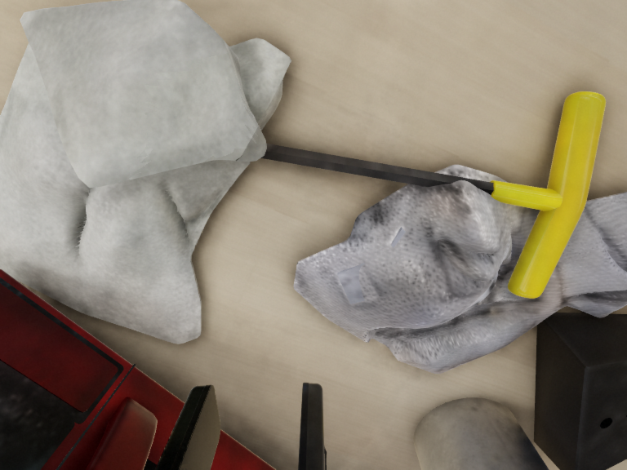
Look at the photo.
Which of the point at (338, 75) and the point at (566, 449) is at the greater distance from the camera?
The point at (566, 449)
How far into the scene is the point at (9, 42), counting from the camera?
193 mm
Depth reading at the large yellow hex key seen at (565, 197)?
198 mm
